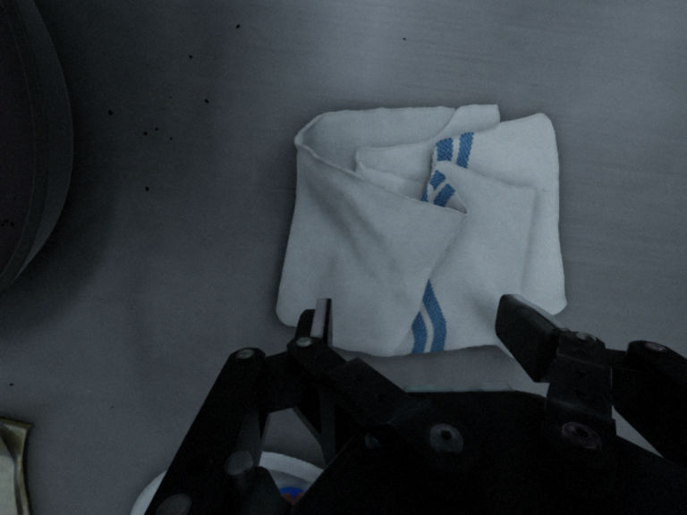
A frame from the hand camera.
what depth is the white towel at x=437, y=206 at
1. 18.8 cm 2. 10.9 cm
1
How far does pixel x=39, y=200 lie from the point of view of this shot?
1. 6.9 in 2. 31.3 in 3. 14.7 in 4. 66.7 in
1
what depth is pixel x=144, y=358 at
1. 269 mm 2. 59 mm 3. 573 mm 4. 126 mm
1
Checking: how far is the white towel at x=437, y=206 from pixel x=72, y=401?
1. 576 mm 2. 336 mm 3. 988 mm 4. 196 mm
2
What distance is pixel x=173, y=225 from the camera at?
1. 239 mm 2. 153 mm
1
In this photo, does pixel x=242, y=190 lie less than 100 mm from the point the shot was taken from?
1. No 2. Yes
1
